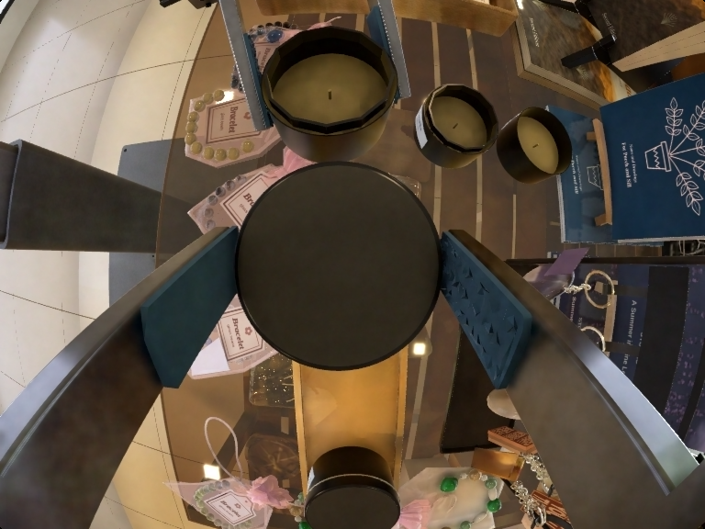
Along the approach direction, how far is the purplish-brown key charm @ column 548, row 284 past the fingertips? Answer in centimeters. 5.5 cm
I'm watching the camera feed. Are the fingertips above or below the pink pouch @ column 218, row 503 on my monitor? above
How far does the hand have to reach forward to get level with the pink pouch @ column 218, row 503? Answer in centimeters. 2.4 cm
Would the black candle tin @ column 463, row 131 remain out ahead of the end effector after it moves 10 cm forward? yes
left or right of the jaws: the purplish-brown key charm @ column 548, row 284 right
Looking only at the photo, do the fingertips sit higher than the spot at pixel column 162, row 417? yes
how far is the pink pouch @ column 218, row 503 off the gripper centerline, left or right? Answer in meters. 0.136 m to the left
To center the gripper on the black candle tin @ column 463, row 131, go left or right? right
